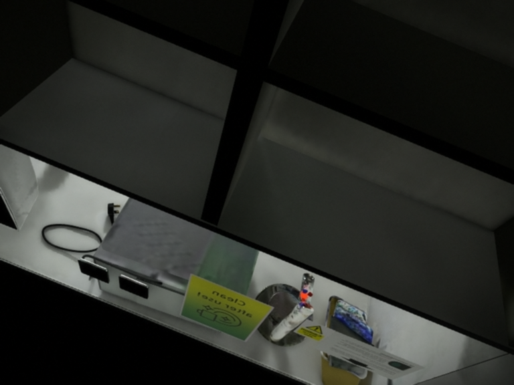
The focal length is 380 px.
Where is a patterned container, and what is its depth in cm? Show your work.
Position in the image: (359, 313)
Edges: (336, 302), (366, 319)
Span in pixels = sqrt((366 - 336)**2 + (319 - 302)**2) = 34 px
True span ~ 11.6 cm
Depth = focal length * true span / span in pixels = 380 * 11.6 / 34 = 129.6 cm
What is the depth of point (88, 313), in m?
1.366
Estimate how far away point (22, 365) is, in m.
1.804
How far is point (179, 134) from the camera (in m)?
0.792
